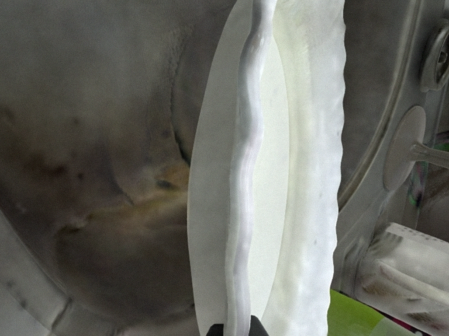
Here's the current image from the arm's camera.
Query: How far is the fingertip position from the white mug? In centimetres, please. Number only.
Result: 28.6
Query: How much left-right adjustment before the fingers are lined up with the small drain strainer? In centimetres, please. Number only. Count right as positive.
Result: +19.2
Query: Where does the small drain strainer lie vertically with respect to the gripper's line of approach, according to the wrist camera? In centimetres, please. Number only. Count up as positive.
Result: +2.4
